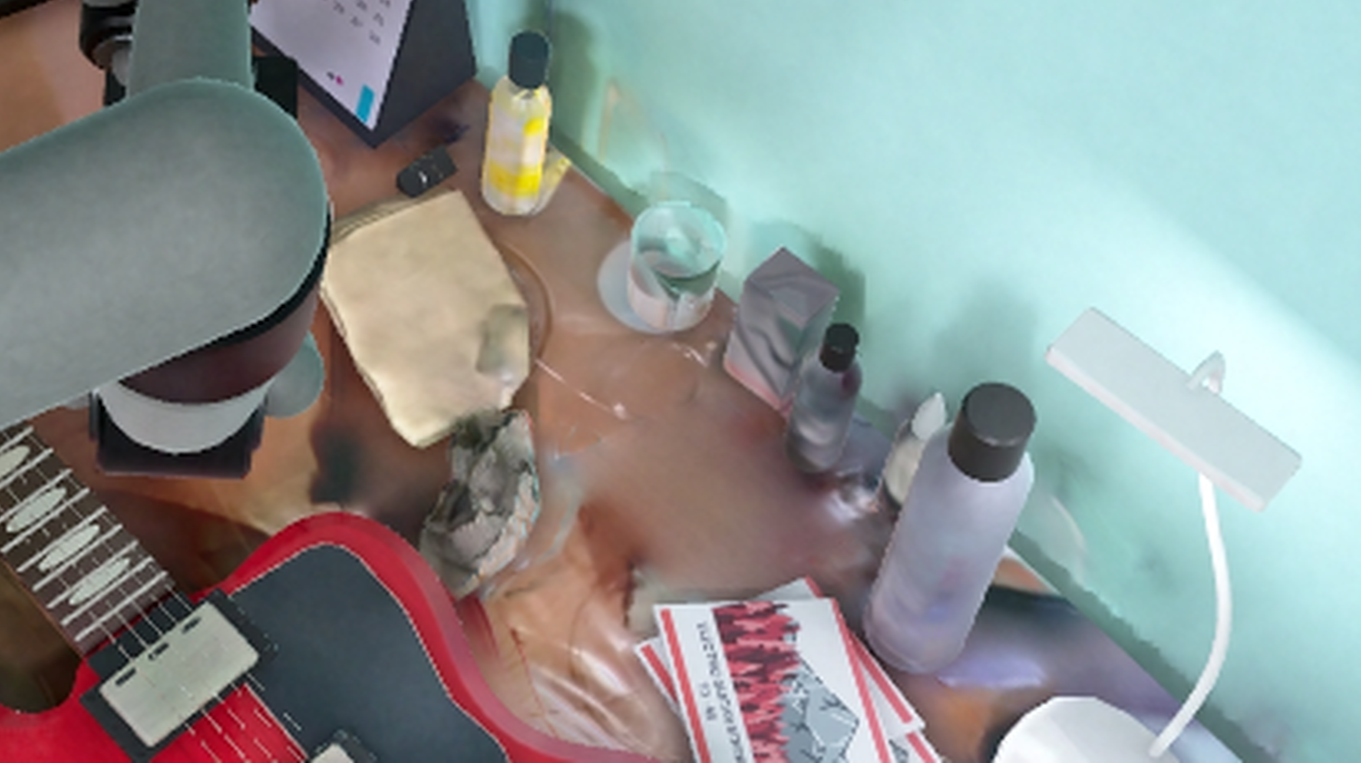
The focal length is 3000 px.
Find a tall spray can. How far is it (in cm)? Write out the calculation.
Pixel: (962, 500)
Opposite edges: (902, 507), (1003, 545)
Size in pixels = sqrt((1003 - 902)^2 + (545 - 507)^2) = 108 px
Actual size: about 5.1 cm
Distance from the camera = focal length * actual size / size in pixels = 3000 * 5.1 / 108 = 141.7 cm
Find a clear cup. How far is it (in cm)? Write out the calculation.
Pixel: (698, 246)
Opposite edges: (672, 329), (681, 201)
Size in pixels = sqrt((681 - 672)^2 + (329 - 201)^2) = 128 px
Actual size: about 6.9 cm
Distance from the camera = focal length * actual size / size in pixels = 3000 * 6.9 / 128 = 161.7 cm
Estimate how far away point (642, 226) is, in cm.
161.8
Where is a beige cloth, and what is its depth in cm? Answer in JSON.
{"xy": [398, 259], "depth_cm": 164.4}
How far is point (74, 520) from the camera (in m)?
1.469
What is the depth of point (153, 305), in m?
0.935
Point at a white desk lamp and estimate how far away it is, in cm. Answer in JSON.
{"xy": [1256, 460], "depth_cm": 124.4}
